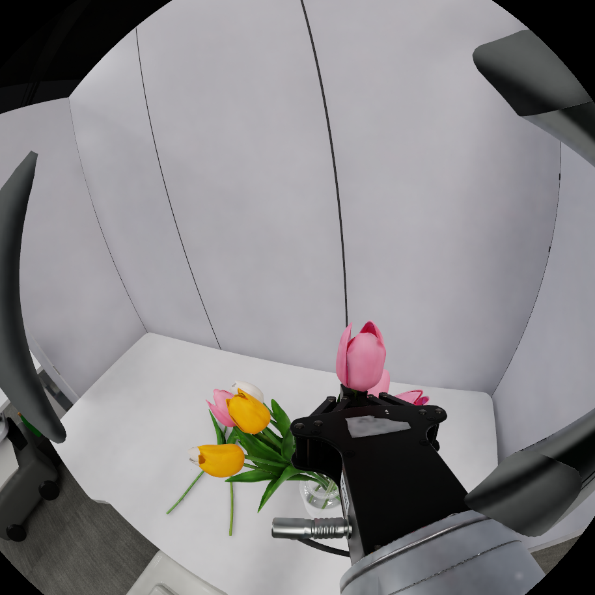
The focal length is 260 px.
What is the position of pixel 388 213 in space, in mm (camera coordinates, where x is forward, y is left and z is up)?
(411, -159, 145)

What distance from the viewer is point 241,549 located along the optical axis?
28.9 cm

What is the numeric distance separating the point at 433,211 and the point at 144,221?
0.70 m

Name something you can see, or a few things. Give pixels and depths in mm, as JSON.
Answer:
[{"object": "orange-yellow tulip", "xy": [213, 463], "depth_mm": 189}]

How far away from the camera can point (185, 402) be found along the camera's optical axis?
0.61 m

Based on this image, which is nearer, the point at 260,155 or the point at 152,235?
the point at 260,155

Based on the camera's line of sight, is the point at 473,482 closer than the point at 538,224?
No

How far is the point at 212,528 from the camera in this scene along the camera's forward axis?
0.32m

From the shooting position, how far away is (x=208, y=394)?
62.9 centimetres

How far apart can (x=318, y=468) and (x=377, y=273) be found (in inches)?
16.34

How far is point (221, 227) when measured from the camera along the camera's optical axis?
1.785ft

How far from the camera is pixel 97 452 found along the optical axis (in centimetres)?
45.2

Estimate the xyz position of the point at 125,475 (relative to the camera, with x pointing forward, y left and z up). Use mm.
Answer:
(407, 407, -422)

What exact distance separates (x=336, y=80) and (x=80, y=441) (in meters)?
1.06

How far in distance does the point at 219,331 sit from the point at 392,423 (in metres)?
0.69

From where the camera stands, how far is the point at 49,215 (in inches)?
19.99

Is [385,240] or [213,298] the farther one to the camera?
[213,298]

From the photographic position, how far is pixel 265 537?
0.31 m
